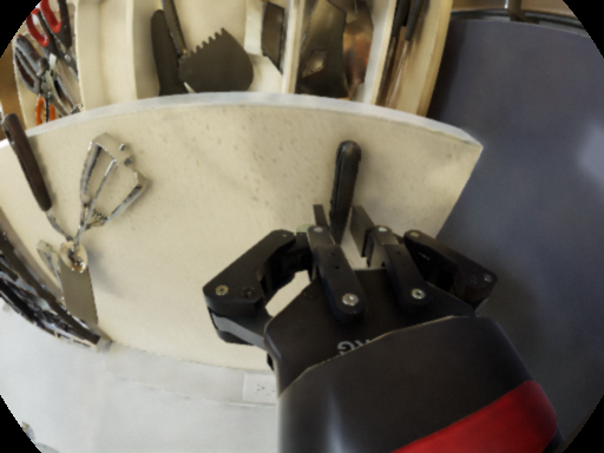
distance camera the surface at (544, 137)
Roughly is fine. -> 9 centimeters
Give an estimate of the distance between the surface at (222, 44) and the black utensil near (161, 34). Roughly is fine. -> 9 centimeters
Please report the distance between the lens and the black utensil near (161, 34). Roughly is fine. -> 18 centimeters
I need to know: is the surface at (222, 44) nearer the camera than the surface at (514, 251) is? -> no
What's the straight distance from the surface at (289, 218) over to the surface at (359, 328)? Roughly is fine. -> 14 centimeters
